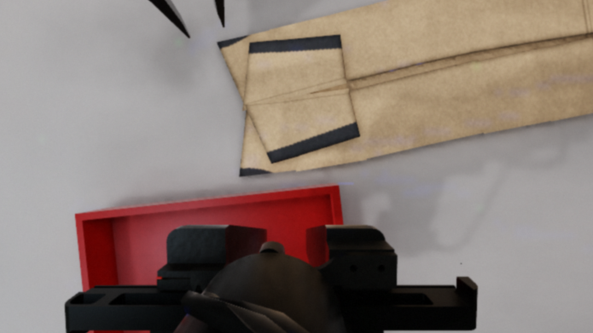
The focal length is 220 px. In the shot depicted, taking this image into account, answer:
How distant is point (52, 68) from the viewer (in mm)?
296

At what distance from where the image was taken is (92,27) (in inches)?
11.51

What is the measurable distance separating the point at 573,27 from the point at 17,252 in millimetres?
719

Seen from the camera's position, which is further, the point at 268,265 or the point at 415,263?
the point at 415,263

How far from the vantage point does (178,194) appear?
281 mm

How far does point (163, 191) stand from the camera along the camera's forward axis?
0.283 m

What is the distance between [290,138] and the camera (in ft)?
0.844

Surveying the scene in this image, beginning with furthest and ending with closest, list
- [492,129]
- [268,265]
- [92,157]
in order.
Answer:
1. [92,157]
2. [492,129]
3. [268,265]

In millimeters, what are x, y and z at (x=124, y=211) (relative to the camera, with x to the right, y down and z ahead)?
(-186, 49, 245)

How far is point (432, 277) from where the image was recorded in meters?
0.256

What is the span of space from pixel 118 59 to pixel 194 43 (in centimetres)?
10.2

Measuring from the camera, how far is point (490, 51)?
0.816 ft

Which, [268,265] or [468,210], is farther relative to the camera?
[468,210]

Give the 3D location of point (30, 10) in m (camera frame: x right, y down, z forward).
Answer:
(-0.346, -0.203, 0.299)

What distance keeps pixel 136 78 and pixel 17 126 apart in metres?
0.173

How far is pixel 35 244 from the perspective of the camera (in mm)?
296

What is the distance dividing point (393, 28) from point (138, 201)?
14.62 inches

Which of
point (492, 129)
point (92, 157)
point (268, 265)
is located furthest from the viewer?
point (92, 157)

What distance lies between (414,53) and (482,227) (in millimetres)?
216

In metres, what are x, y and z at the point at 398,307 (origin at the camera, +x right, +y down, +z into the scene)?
(0.041, 0.057, 0.089)

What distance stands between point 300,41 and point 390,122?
0.455ft

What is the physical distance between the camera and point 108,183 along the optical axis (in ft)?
0.948

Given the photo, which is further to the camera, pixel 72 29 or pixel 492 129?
pixel 72 29
